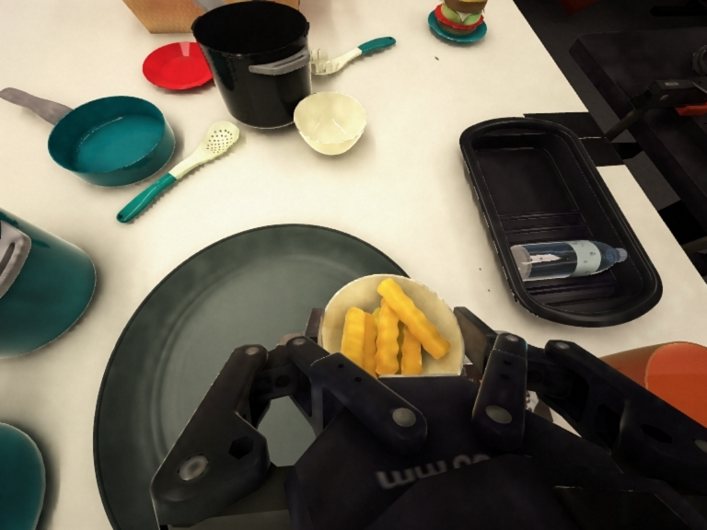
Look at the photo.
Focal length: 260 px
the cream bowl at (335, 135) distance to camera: 32.4 cm
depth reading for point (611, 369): 9.4 cm
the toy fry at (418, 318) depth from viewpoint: 15.5 cm
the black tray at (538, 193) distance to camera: 31.1 cm
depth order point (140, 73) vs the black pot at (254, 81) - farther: point (140, 73)
